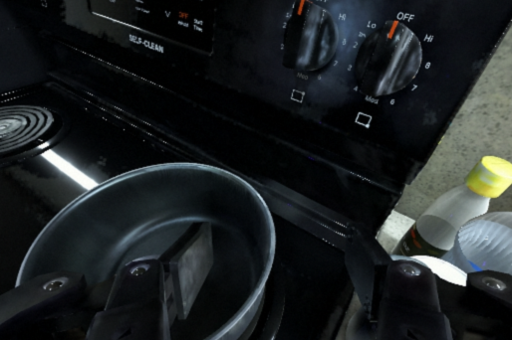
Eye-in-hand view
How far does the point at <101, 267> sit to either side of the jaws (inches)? The lateral offset of the point at <101, 267> from the gripper fingertips is 8 in to the left.
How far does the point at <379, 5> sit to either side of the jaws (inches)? The lateral offset of the point at <379, 5> from the gripper fingertips is 3 in to the right.
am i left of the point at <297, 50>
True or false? true
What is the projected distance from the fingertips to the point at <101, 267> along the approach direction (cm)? The forward distance from the fingertips along the gripper's axis to the point at <101, 267> is 13 cm.
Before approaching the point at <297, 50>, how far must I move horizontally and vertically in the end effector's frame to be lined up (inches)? To line the gripper up with the point at <297, 50> in its own frame, it should move 1 in to the right and 4 in up.
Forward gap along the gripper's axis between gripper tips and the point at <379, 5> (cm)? The forward offset of the point at <379, 5> from the gripper's fingertips along the approach axis is 12 cm.
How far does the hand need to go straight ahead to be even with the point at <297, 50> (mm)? The remaining forward travel before the fingers are even with the point at <297, 50> is 118 mm.
